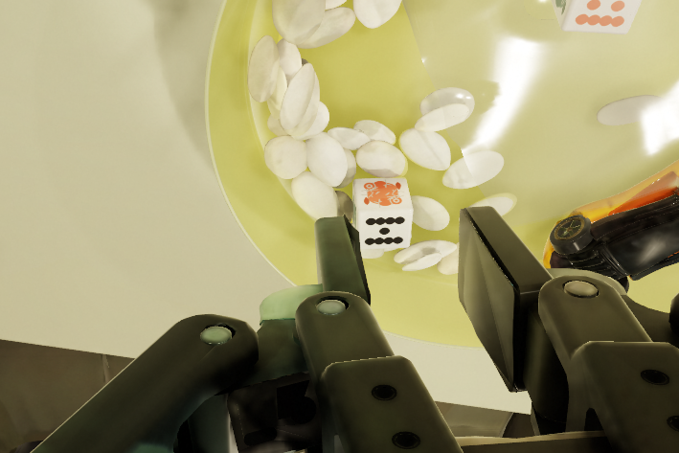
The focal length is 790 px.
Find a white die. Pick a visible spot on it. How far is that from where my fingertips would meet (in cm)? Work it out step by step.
Where the fingertips would meet: at (402, 253), depth ~ 17.0 cm
White die: at (377, 219), depth ~ 22.6 cm
Ahead = object depth - fingertip depth = 22.6 - 17.0 = 5.6 cm
Right of the fingertips ~ 0.3 cm
Down from the fingertips ~ -0.6 cm
Distance = sqrt(ahead**2 + right**2 + down**2) = sqrt(5.6**2 + 0.3**2 + (-0.6)**2) = 5.6 cm
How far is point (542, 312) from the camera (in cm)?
12.3
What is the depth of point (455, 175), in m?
0.232
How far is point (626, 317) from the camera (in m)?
0.114
